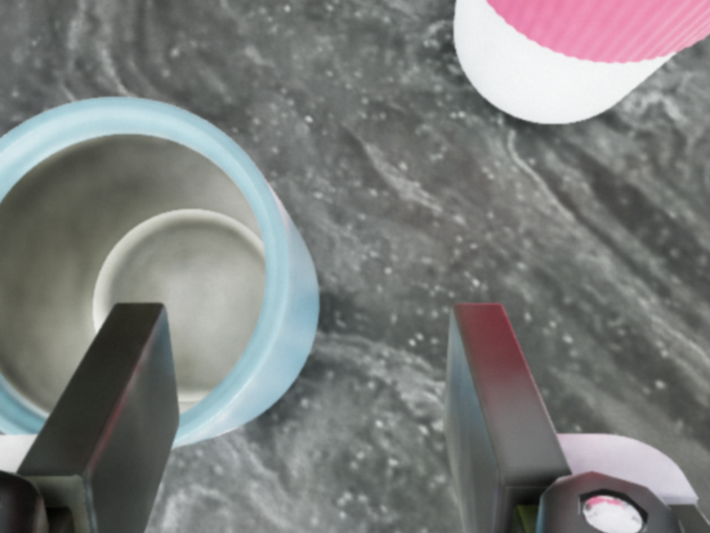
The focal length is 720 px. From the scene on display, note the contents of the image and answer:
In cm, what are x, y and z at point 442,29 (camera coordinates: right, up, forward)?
(3.1, 8.4, 25.7)

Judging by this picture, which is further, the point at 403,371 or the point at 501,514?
the point at 403,371

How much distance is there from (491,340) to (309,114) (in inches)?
6.90

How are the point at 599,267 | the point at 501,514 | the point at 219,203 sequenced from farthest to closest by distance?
the point at 599,267 > the point at 219,203 > the point at 501,514

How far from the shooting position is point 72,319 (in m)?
0.218

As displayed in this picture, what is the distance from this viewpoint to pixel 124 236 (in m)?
0.236

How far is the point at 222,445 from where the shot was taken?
23.7 centimetres

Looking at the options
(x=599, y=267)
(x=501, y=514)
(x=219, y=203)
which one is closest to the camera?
(x=501, y=514)

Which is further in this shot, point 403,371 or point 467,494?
point 403,371

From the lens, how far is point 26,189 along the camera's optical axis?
177 mm

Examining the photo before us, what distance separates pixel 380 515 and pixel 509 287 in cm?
8.5

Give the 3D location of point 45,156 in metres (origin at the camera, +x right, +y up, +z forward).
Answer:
(-0.074, 0.026, 0.172)

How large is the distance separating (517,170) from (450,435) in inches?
6.38

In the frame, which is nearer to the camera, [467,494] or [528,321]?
[467,494]

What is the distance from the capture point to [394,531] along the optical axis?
0.763 feet

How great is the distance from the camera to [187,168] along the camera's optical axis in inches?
7.64

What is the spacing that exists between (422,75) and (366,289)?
7.8cm

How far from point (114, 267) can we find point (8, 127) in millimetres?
68

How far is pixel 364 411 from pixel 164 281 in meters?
0.079

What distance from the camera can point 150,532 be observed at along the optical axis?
0.234 meters

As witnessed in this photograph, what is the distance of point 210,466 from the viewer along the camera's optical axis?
23.6 centimetres

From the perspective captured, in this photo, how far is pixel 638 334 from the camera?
24.0 cm

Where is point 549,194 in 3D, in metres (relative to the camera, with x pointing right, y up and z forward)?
(0.066, 0.024, 0.247)
